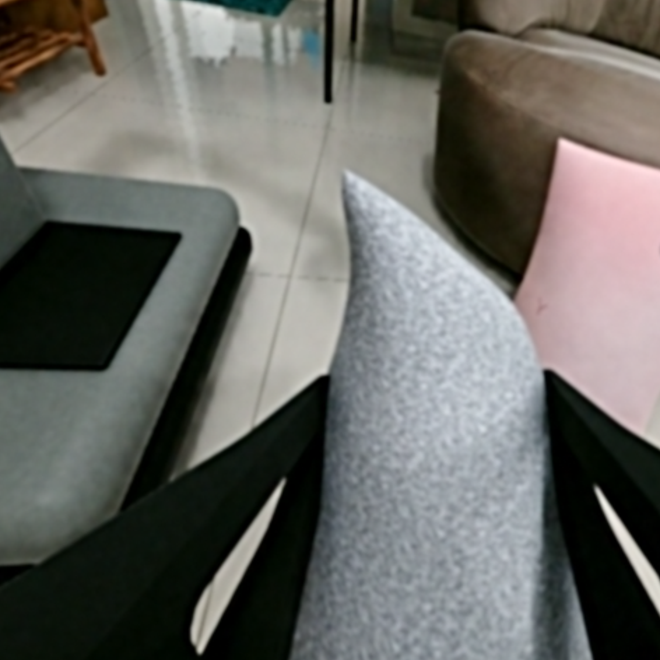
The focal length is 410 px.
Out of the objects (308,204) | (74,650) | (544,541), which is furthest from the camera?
(308,204)

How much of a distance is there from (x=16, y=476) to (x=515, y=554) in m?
0.434

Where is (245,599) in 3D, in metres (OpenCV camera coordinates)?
(-0.011, 0.049, 0.101)

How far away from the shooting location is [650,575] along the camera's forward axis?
50.6 centimetres

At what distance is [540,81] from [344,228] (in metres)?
0.503

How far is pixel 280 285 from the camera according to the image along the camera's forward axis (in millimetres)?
811

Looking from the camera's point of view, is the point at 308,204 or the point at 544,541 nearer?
the point at 544,541

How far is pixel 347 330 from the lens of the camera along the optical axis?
101 mm

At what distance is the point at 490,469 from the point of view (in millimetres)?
88

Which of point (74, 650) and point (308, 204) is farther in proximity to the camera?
point (308, 204)

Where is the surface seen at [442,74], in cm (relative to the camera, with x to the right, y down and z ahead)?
(23.7, -52.8, 72.5)

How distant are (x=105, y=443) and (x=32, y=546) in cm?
7.4

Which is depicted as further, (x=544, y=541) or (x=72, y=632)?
(x=544, y=541)

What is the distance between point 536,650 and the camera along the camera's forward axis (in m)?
0.088

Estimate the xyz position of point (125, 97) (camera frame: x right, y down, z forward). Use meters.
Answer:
(-0.500, -0.656, 1.215)

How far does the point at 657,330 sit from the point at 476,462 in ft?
1.801

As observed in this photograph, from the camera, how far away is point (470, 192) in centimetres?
73.4

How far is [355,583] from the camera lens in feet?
0.326

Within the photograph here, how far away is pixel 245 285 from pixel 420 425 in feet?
2.450

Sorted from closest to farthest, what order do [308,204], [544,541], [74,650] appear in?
[74,650] < [544,541] < [308,204]

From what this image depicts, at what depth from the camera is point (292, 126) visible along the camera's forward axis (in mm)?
1163

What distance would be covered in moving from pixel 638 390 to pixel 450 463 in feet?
2.020

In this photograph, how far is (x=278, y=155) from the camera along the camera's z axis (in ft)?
3.509
